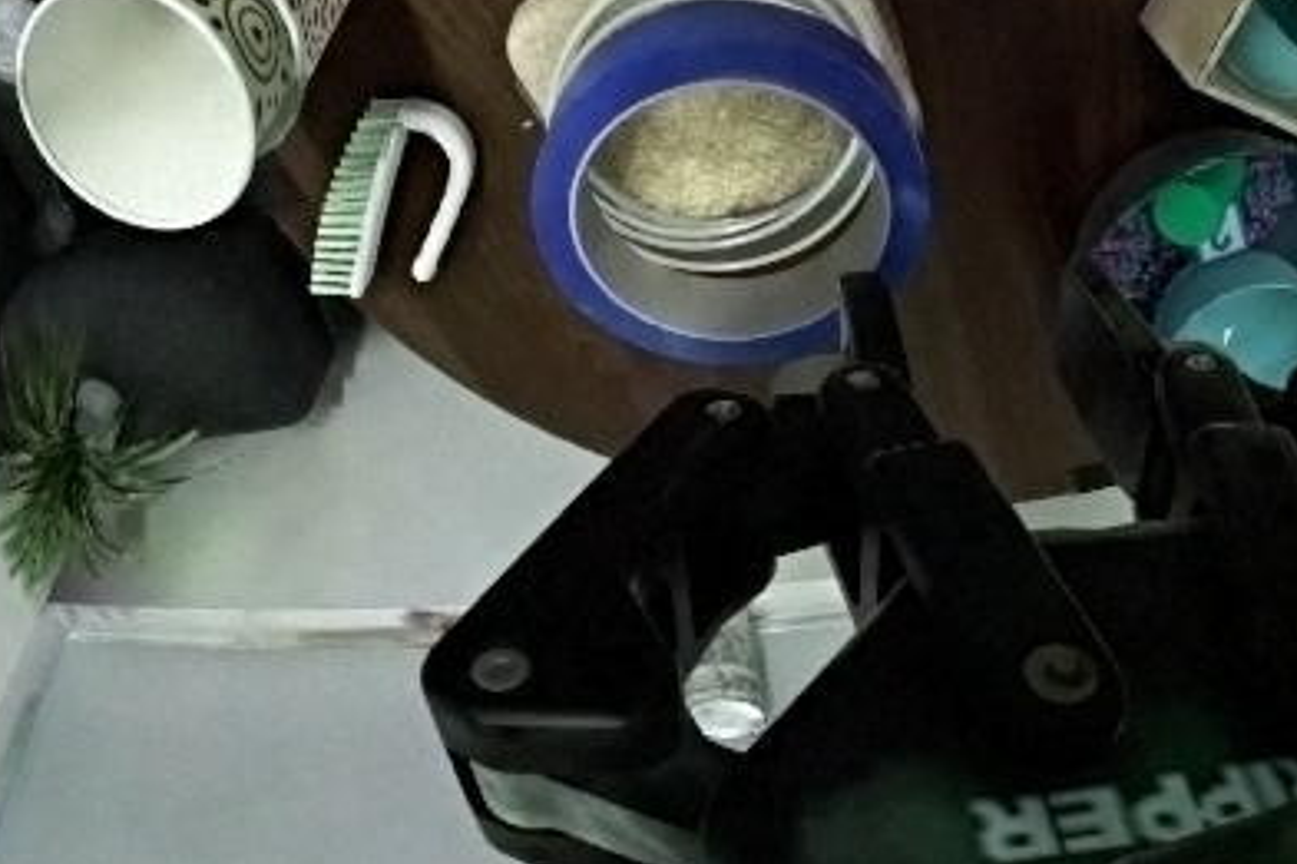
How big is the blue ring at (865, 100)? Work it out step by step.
Real size: about 9.4 cm
Edges: (533, 182), (925, 182)
Size in the image = 925 - 533 = 392 px
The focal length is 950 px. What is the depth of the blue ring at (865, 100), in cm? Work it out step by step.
Distance = focal length * real size / size in the image = 950 * 9.4 / 392 = 22.8 cm
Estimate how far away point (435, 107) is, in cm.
38.8
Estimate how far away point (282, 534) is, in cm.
118.8
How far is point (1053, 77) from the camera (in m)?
0.392
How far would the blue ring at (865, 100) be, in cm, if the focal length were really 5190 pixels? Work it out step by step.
Distance = focal length * real size / size in the image = 5190 * 9.4 / 392 = 124.5 cm
